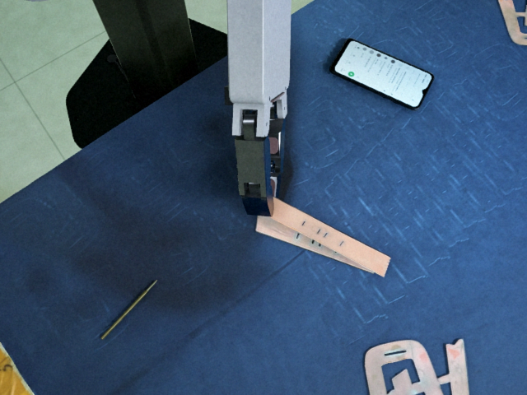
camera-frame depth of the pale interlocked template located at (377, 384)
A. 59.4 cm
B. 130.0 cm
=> A. 59.4 cm
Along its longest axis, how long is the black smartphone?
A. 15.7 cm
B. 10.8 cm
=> A. 15.7 cm
